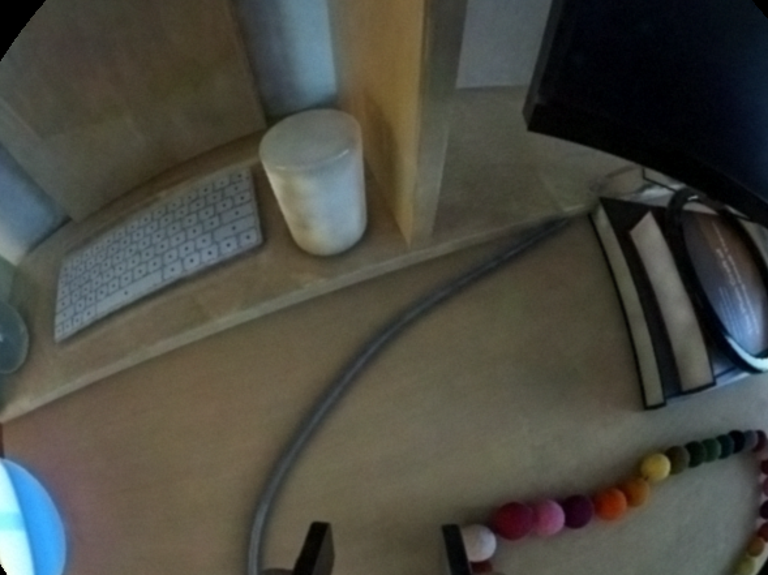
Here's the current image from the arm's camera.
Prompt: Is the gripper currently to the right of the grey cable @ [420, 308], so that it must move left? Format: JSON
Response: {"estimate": false}

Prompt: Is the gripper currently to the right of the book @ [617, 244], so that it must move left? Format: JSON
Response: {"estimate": false}

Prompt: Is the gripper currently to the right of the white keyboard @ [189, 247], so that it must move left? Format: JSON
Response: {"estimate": true}

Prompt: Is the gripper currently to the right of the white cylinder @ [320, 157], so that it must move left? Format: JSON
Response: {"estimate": true}

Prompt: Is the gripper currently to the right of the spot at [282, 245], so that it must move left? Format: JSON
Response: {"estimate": true}

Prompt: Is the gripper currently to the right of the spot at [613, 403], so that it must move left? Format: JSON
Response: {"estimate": false}

